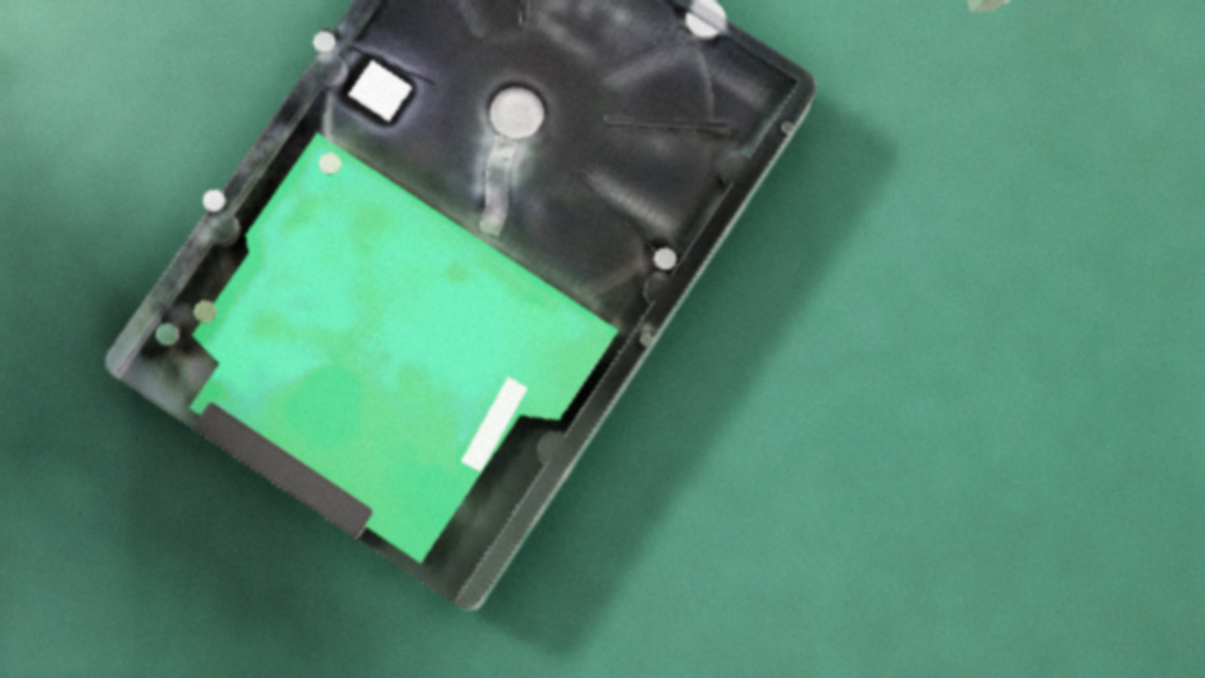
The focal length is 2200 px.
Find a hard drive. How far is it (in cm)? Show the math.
Position in the image: (439, 353)
Edge pixels: (282, 101), (652, 348)
Span in pixels = sqrt((652 - 282)**2 + (348 - 101)**2) = 445 px
Real span ~ 10.3 cm
Distance from the camera = focal length * real span / span in pixels = 2200 * 10.3 / 445 = 50.9 cm
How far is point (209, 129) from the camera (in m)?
0.534
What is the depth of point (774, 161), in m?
0.526
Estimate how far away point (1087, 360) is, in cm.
52.9
